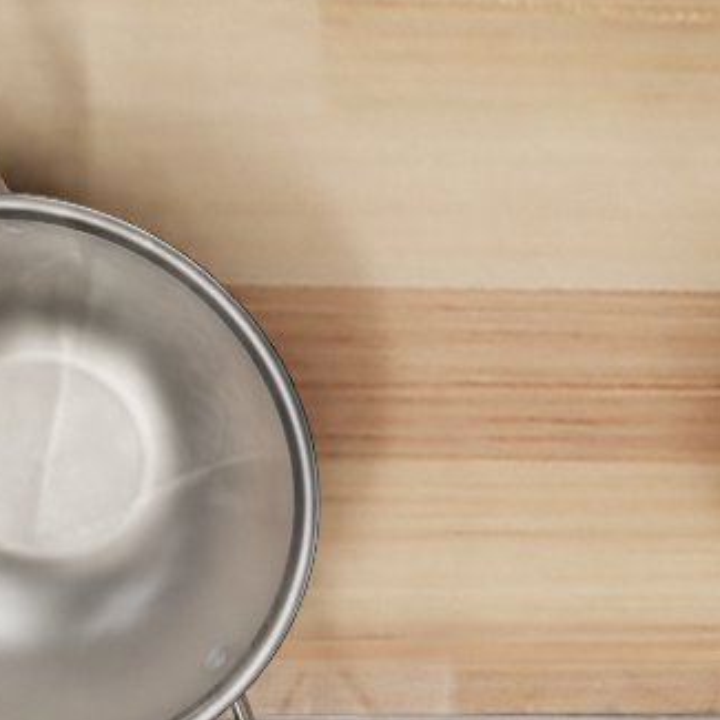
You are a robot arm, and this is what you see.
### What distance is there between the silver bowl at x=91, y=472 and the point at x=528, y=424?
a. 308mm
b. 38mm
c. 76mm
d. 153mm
c.

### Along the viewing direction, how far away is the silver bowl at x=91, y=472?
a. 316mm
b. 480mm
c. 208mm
a.

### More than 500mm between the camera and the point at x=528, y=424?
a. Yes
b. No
b.

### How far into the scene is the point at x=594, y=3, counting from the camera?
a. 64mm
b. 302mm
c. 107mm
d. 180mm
b.

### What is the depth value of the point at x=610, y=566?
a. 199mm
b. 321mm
b.

